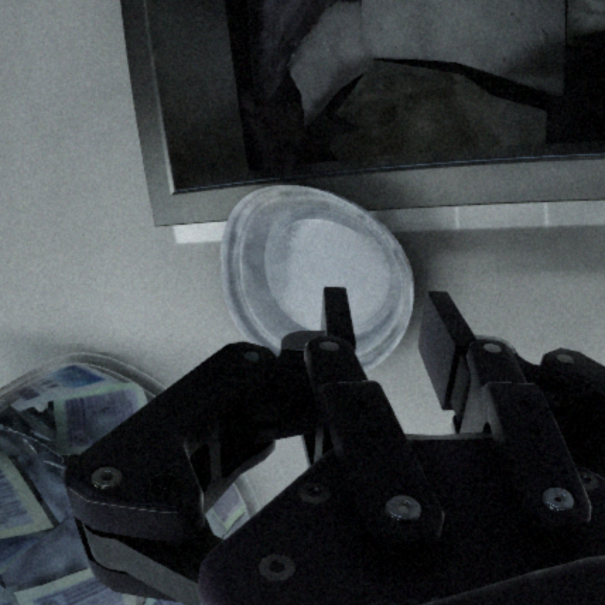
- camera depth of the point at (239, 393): 11.0 cm
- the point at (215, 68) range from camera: 29.4 cm
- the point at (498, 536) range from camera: 7.4 cm
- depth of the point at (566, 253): 19.6 cm
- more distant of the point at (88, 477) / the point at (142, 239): The point at (142, 239)
